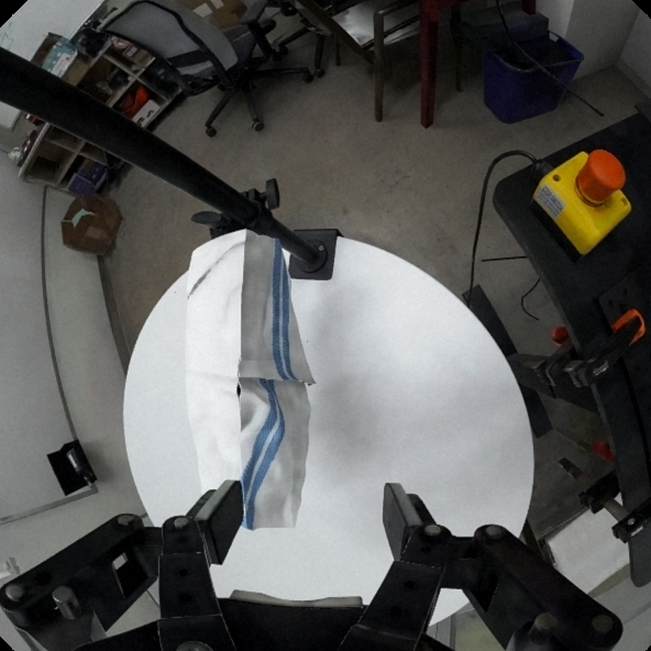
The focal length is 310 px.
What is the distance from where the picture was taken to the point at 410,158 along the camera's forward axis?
114.1 cm

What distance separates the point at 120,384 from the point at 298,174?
148.6cm

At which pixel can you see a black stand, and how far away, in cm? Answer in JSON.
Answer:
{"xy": [131, 149], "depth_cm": 15.7}

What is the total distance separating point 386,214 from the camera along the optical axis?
1.17 meters

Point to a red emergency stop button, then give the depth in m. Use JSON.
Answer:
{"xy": [606, 178], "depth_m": 0.148}

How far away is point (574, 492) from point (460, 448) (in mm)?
1046

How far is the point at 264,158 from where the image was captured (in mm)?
1387

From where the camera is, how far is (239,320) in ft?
0.76

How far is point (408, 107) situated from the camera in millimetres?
1148

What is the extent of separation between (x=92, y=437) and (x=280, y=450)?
1501mm

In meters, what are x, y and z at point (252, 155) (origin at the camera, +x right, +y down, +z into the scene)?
(-0.382, -0.885, 1.415)

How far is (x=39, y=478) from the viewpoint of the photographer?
2.577 ft

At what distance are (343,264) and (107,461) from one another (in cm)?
150.4

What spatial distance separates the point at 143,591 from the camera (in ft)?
0.20

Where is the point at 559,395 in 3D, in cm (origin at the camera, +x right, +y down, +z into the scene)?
(49.2, 14.5, 51.0)

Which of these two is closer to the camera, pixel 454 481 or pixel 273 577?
pixel 454 481

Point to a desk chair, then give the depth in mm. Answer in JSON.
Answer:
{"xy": [190, 53], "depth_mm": 916}

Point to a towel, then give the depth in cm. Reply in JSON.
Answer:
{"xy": [225, 295], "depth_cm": 23.4}

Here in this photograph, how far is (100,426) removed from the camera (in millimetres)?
1233

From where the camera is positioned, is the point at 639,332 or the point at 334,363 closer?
the point at 639,332

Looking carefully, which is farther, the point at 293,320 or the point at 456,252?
the point at 456,252
